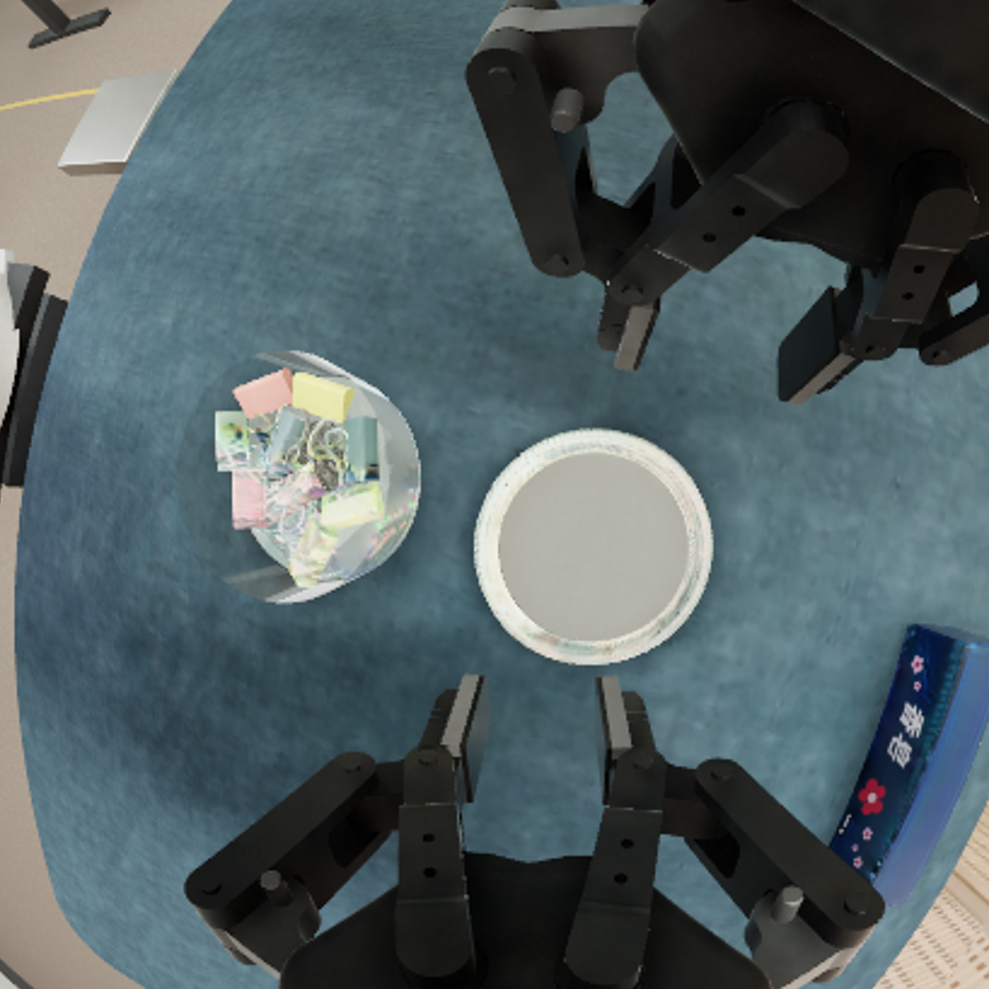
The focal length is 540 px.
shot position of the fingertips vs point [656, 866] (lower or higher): higher
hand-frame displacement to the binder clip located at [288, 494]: 10.5 centimeters to the left, 5.3 centimeters up, 5.7 centimeters forward
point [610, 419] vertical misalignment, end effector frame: 7.6 centimeters up
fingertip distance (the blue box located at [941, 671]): 20.1 centimeters
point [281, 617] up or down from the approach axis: down
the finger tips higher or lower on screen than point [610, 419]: lower
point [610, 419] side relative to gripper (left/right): right
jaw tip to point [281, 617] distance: 15.8 centimeters
